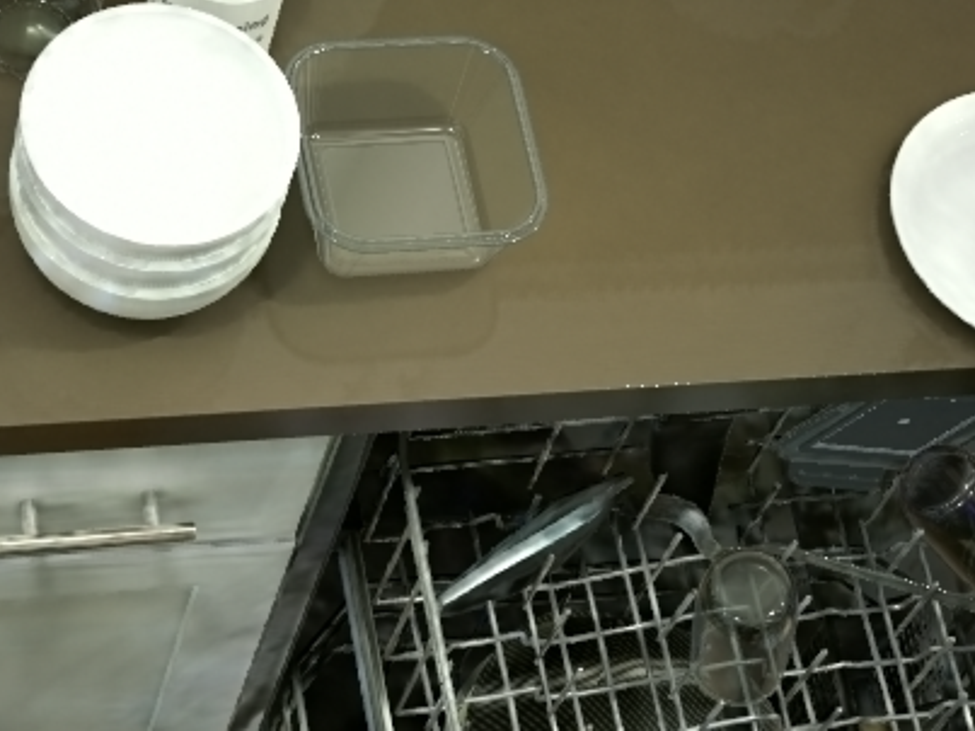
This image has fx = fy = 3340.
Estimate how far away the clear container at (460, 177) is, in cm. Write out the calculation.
Physical span ≈ 14.7 cm
Edge pixels: (403, 36), (434, 271)
Span in the image = sqrt((434 - 403)^2 + (271 - 36)^2) = 237 px
Distance from the camera = focal length * physical span / span in the image = 3340 * 14.7 / 237 = 207.2 cm
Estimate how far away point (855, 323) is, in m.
2.104
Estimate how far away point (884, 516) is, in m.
2.738
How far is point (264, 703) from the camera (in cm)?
246.1
